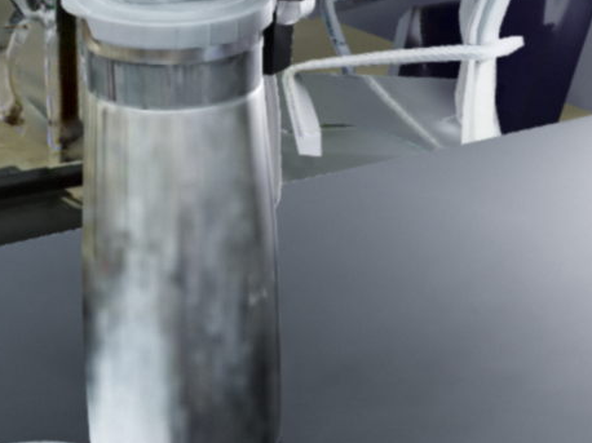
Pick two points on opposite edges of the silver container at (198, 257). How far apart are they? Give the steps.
True size: about 8.9 cm
Endpoints: (82, 258), (277, 257)
Size in pixels = sqrt((277 - 82)^2 + (258 - 257)^2) = 195 px
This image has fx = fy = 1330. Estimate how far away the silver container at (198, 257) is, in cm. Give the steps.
Distance = focal length * true size / size in pixels = 1330 * 8.9 / 195 = 60.7 cm
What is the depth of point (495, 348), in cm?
91.9
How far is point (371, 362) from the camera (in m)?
0.896
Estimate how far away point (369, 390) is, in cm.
86.0
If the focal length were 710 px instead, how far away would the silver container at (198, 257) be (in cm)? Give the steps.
Distance = focal length * true size / size in pixels = 710 * 8.9 / 195 = 32.4 cm
